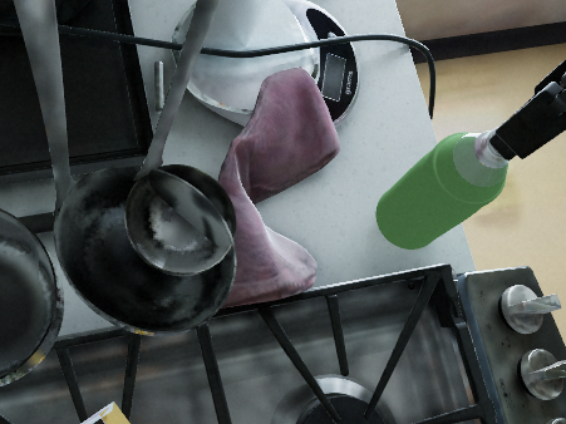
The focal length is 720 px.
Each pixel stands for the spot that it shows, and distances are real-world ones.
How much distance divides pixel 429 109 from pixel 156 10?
14.78 inches

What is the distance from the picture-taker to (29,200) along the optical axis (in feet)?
2.315

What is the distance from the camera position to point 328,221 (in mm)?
771

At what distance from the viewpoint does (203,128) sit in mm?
774

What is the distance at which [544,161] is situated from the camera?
1949mm

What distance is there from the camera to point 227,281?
0.987 feet

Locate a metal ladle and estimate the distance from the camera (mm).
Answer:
(99, 262), 320 mm

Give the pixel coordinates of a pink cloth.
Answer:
(304, 128)

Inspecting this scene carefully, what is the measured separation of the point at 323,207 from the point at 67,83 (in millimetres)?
296

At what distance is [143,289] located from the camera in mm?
323

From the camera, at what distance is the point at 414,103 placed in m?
0.841

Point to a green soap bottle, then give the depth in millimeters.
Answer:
(407, 220), 714 millimeters

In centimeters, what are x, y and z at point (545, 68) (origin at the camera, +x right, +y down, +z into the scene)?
(68.7, -37.2, 204.4)

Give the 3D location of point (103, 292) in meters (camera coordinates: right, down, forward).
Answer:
(-0.081, 0.036, 0.315)

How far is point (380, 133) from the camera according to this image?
81.9 centimetres

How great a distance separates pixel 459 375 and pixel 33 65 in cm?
66.6

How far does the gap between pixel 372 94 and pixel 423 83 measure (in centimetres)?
116.0
